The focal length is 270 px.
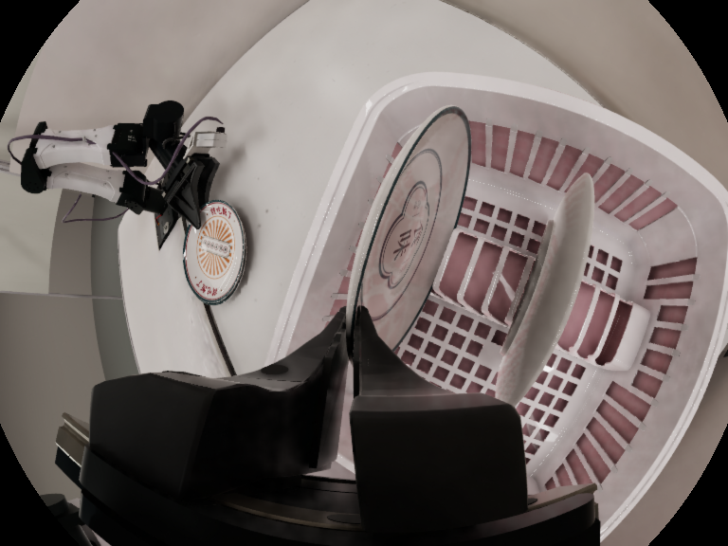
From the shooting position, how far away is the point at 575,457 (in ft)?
0.544

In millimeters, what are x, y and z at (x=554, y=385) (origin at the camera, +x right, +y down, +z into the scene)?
(205, 121, 225)

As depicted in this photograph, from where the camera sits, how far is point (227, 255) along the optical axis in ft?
1.351

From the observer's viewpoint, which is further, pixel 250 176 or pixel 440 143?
pixel 250 176

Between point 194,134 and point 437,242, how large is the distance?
40.4 cm

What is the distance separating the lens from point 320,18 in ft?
1.376

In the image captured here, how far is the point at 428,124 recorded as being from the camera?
9.7 centimetres

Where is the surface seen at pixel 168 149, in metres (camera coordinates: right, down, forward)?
(-0.348, -0.220, 0.360)

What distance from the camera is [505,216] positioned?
0.861ft

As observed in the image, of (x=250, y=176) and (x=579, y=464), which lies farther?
(x=250, y=176)

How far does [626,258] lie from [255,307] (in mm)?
497

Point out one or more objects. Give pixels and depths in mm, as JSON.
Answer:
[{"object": "white plate", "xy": [575, 222], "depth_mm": 98}]

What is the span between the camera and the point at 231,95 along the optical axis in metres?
0.504

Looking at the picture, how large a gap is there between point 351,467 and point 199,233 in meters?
0.454

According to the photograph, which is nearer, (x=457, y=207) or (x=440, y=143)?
(x=440, y=143)

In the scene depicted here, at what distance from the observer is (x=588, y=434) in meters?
0.165

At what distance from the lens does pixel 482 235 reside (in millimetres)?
258

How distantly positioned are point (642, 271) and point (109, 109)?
1159 millimetres
